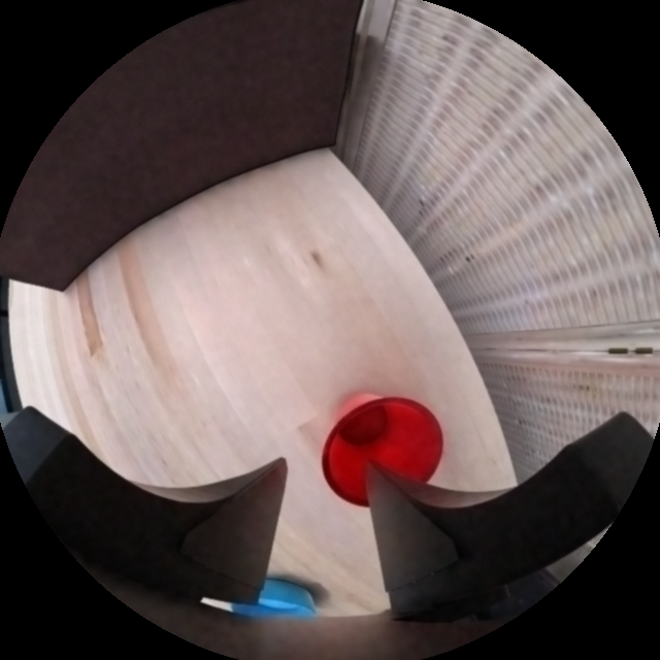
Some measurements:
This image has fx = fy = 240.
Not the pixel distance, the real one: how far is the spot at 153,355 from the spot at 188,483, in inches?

5.7in

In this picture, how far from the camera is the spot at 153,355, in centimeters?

19.7cm

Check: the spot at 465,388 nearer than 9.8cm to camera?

no

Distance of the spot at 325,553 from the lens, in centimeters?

18.9cm

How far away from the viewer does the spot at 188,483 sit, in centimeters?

18.7cm

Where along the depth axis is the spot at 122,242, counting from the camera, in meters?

0.202m

